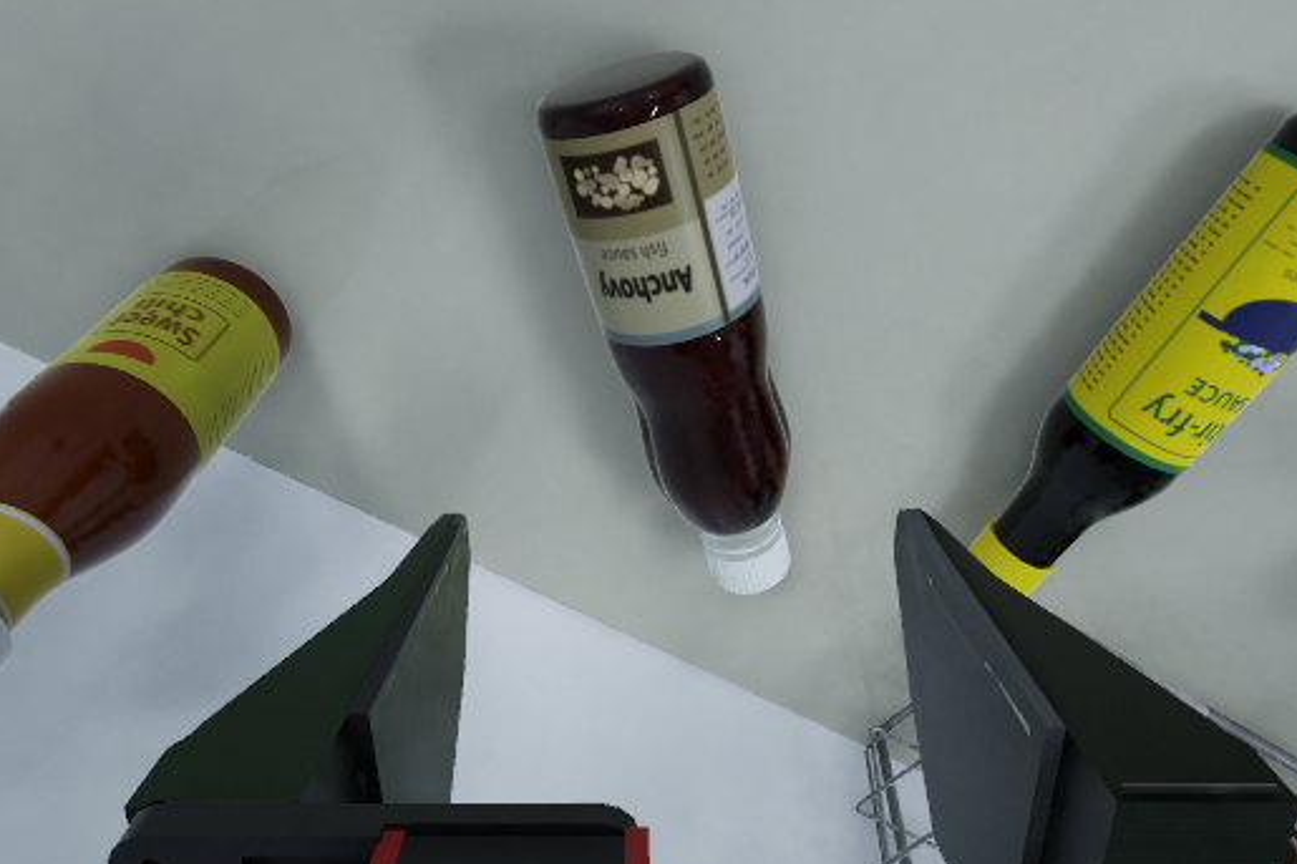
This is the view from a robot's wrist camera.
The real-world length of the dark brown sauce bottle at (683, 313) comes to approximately 16.3 cm.
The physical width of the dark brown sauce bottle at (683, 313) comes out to 5.1 cm.
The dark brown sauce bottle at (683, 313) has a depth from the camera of 26.2 cm.
